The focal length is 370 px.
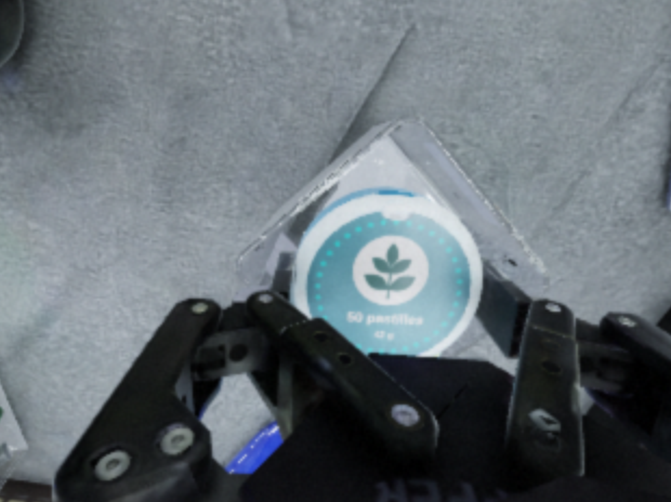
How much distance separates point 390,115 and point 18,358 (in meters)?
0.303

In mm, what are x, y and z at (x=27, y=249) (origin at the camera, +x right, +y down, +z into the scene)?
(-200, -4, 234)

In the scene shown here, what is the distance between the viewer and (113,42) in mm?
182

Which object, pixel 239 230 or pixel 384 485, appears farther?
pixel 239 230

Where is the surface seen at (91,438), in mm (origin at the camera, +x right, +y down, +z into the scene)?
(-43, 31, 69)

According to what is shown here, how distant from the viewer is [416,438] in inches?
2.70

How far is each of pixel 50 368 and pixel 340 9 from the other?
309 mm

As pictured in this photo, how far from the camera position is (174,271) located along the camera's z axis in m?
0.243

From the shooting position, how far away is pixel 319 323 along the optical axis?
0.097 m

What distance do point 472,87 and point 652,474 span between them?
185mm

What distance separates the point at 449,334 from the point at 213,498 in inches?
4.51

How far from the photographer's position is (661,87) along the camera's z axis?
203 mm

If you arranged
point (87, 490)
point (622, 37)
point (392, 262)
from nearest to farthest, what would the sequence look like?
point (87, 490), point (392, 262), point (622, 37)

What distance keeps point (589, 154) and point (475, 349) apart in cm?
14.6

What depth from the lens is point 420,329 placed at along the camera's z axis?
161 millimetres

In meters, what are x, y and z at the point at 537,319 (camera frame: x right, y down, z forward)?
(0.059, 0.018, 0.115)

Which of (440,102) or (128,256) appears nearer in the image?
(440,102)

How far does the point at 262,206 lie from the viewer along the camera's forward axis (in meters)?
0.225

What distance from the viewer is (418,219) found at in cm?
14.2

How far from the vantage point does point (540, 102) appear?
0.204 m

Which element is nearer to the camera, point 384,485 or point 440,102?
point 384,485

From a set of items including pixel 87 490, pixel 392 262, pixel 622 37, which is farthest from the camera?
pixel 622 37

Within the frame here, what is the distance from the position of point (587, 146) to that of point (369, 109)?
13.2cm
